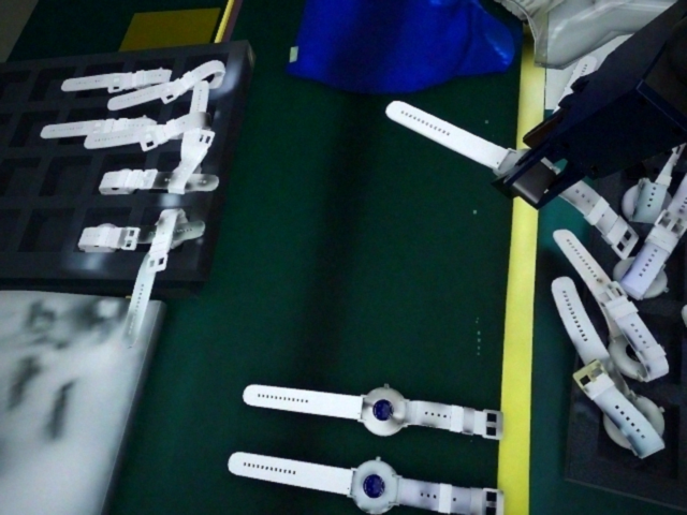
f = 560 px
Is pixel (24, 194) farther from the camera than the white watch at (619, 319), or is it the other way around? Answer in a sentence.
For pixel (24, 194) versus the white watch at (619, 319), the deeper object is pixel (24, 194).
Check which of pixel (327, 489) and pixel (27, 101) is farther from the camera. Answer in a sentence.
Comparing pixel (327, 489) with pixel (27, 101), the object at greater depth is pixel (27, 101).
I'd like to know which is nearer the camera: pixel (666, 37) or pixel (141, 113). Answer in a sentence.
The nearer to the camera, of pixel (666, 37) and pixel (141, 113), is pixel (666, 37).
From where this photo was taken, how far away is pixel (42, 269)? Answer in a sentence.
Along the camera's viewing axis, pixel (42, 269) is 24.9 in out.
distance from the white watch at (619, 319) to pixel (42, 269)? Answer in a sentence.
The actual distance between the white watch at (619, 319) and pixel (42, 269) is close to 23.7 in.
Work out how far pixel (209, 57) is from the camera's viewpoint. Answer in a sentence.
In this image, the depth of pixel (209, 57) is roughly 28.4 in.
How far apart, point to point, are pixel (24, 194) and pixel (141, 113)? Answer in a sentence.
From pixel (24, 194) to pixel (141, 113) it is 7.2 in.
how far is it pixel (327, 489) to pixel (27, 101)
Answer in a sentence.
A straight line from pixel (327, 489) to pixel (27, 101) would be 25.5 in long.
